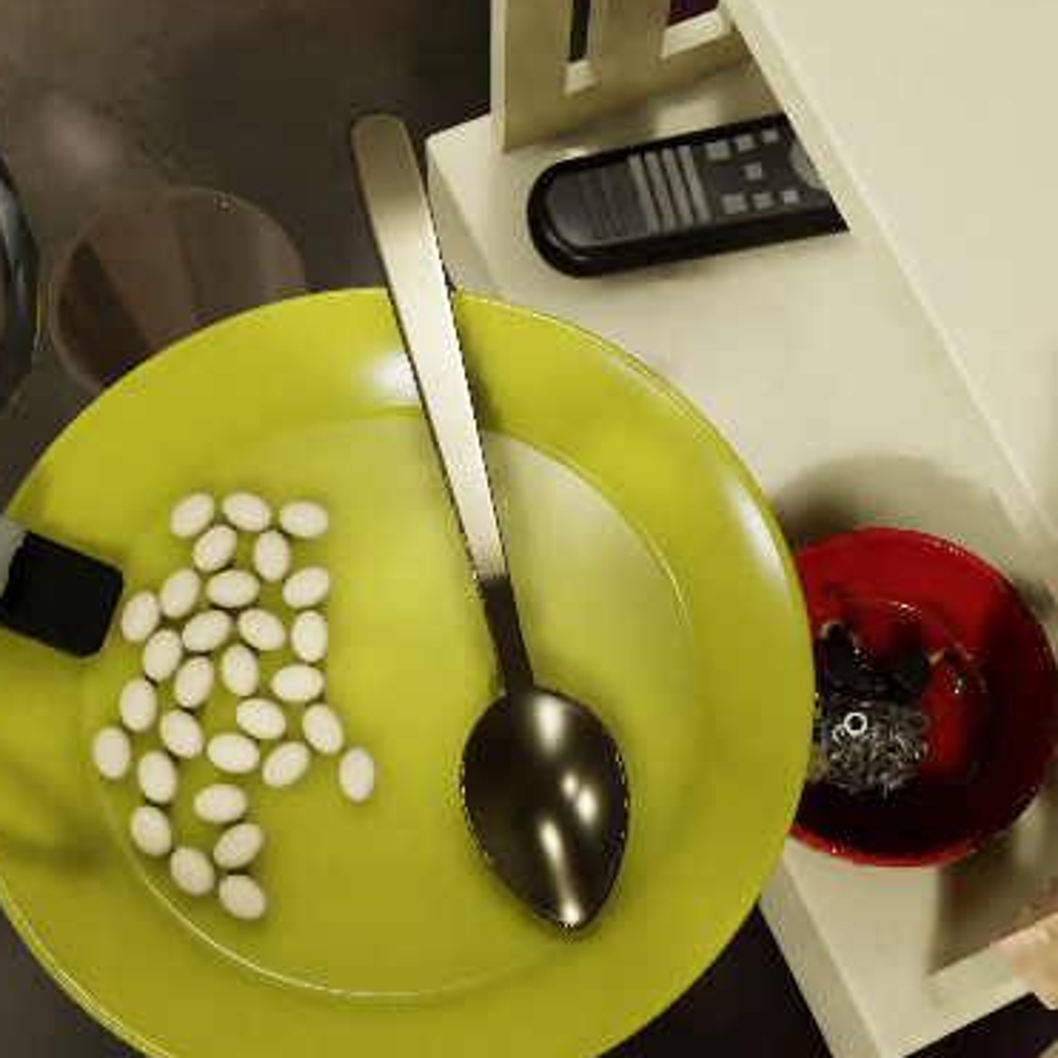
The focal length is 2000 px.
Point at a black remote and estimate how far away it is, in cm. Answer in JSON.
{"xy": [591, 235], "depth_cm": 79.3}
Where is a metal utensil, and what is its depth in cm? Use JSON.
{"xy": [534, 754], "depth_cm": 45.5}
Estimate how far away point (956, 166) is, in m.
0.486
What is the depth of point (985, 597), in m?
0.753
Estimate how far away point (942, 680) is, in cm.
76.6
